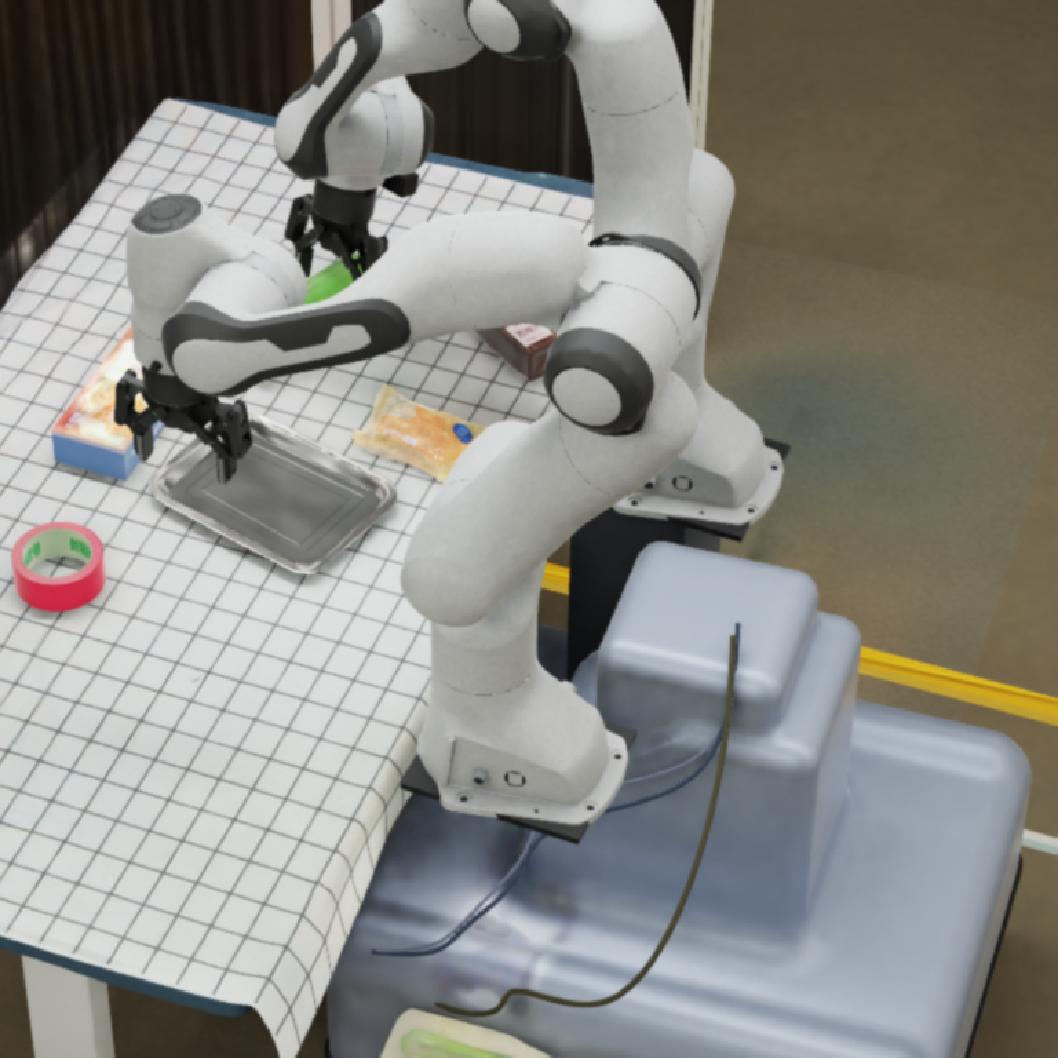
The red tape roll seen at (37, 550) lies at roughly 4.00 m from the camera.
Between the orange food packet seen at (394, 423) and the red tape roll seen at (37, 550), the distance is 0.45 m.
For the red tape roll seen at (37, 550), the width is 0.10 m.
